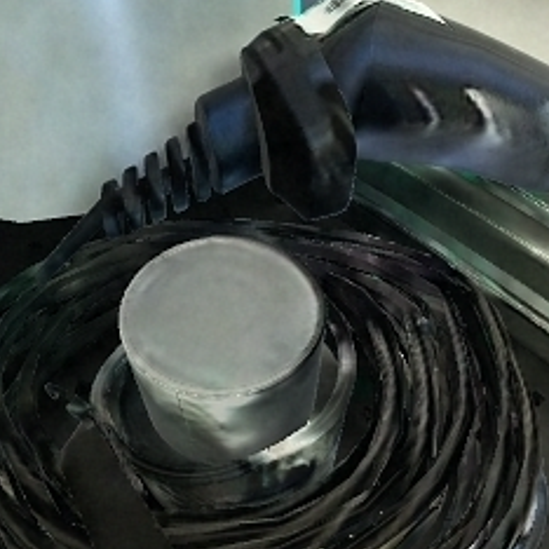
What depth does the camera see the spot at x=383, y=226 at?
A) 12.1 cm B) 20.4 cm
B
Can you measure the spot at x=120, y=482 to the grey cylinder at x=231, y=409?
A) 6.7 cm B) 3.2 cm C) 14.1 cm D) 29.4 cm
B
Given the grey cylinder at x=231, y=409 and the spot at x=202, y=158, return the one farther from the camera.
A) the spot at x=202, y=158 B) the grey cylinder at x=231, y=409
A
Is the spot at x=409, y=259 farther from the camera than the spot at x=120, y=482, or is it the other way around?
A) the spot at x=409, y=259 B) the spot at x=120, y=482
A
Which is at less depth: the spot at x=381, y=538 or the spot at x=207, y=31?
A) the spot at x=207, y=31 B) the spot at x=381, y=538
B
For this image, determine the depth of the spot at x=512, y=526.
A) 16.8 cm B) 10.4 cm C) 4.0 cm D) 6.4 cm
B
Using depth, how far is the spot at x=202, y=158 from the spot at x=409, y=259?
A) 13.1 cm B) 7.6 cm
B
